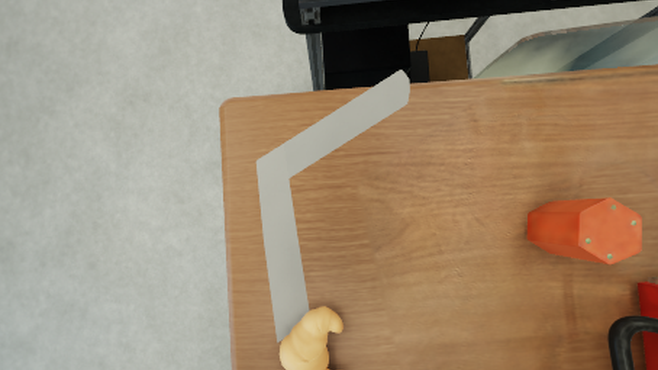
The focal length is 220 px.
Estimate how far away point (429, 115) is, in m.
0.19
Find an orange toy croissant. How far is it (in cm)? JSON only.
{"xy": [312, 356], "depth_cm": 16.3}
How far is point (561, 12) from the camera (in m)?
0.86
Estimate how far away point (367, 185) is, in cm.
18.6
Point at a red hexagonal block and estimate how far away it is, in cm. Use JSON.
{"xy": [621, 234], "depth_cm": 14.2}
